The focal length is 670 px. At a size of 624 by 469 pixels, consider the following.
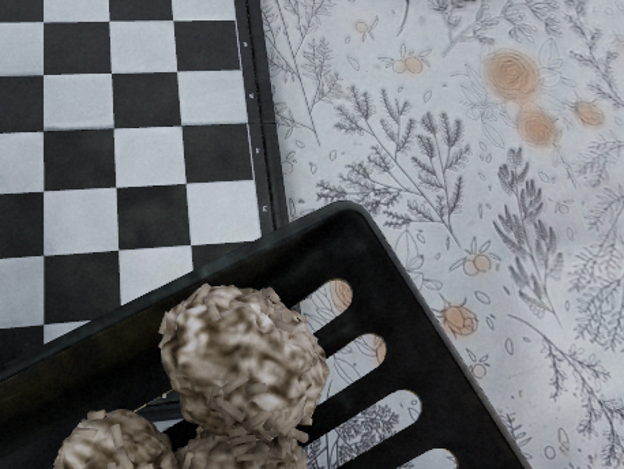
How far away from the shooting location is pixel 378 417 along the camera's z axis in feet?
1.111

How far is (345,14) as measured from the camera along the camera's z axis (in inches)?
17.60

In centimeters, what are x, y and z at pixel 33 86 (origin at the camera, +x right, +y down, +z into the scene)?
(-15.0, -7.9, 37.3)

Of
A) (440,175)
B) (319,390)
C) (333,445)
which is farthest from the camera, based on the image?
(440,175)

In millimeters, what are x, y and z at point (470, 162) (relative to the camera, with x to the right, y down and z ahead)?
(97, -43, 411)

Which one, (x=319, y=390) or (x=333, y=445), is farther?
(x=333, y=445)

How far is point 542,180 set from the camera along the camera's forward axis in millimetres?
411

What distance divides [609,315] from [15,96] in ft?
1.153

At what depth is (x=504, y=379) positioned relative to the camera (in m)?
0.355

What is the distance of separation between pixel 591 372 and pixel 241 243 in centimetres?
20.6

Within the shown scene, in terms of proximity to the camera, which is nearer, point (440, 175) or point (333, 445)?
point (333, 445)

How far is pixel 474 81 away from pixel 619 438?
23.5 cm

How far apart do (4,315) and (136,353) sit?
0.730ft

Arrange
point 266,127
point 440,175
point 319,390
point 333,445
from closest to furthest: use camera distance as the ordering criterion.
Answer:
point 319,390 < point 333,445 < point 266,127 < point 440,175

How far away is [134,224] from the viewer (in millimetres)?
346

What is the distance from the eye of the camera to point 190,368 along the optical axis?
10.0 cm

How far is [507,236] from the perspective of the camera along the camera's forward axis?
392mm

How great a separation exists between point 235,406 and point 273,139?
0.287 meters

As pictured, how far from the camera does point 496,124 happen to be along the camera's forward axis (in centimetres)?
42.5

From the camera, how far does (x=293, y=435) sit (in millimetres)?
103

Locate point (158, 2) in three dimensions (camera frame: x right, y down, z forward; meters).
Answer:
(-0.089, -0.135, 0.406)

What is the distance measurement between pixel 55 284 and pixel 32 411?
21.7 cm
